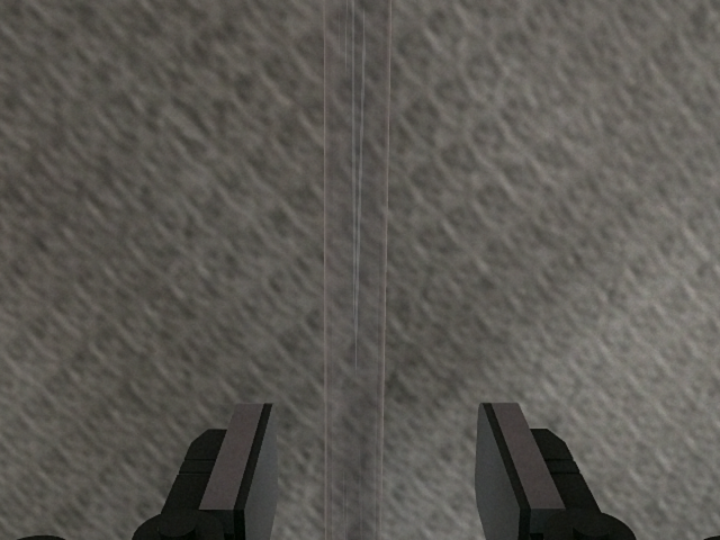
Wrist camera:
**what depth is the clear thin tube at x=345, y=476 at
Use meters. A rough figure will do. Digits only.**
0.18

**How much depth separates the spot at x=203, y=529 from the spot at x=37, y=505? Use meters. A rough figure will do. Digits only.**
0.09

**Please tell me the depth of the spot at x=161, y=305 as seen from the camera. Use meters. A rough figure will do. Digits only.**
0.18

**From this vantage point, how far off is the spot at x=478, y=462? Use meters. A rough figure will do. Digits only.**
0.15

